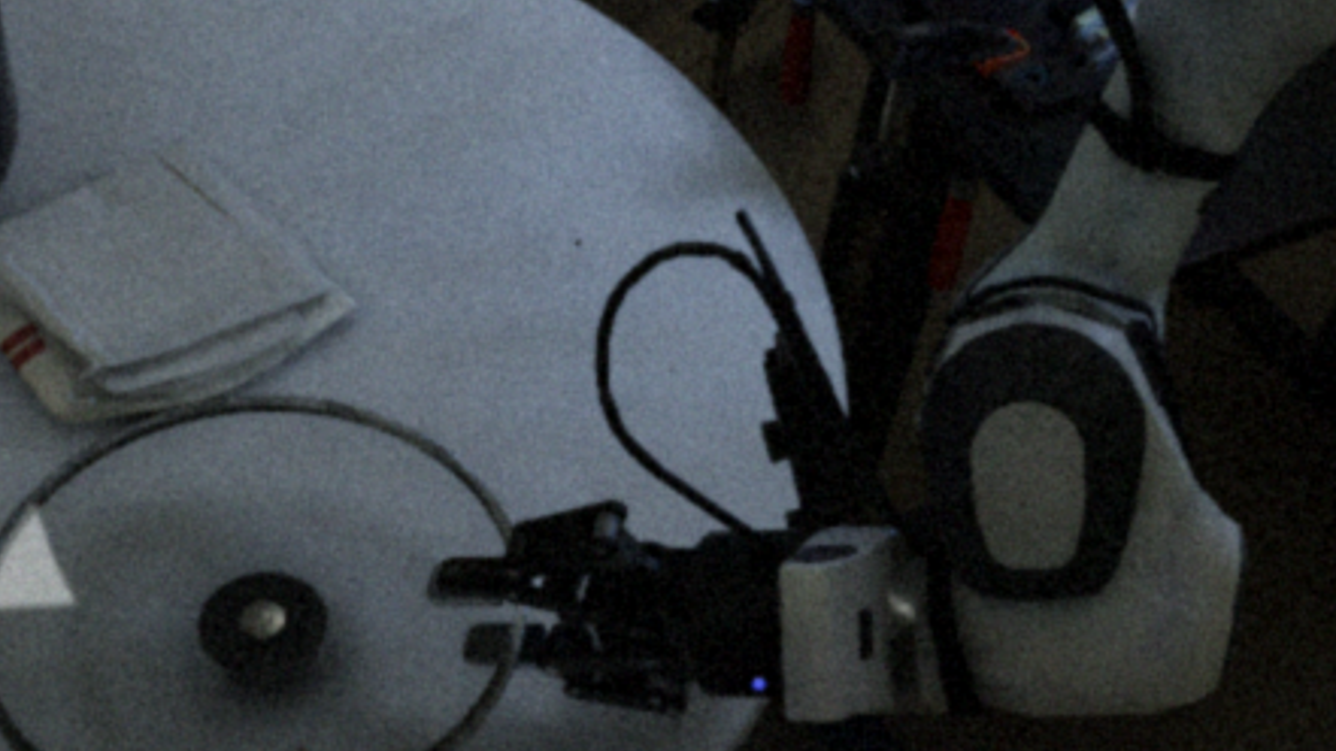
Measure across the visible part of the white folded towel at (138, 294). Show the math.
True size ≈ 16.5 cm
Edge pixels: (9, 357), (281, 227)
Size in the image = sqrt((281 - 9)^2 + (357 - 227)^2) = 301 px
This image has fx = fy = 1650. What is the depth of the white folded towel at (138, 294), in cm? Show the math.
Depth = focal length * true size / size in the image = 1650 * 16.5 / 301 = 90.4 cm
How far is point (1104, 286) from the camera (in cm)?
70.1
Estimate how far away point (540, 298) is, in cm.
99.0
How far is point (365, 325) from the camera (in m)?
0.955
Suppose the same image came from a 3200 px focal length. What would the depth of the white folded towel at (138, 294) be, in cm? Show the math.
Depth = focal length * true size / size in the image = 3200 * 16.5 / 301 = 175.4 cm
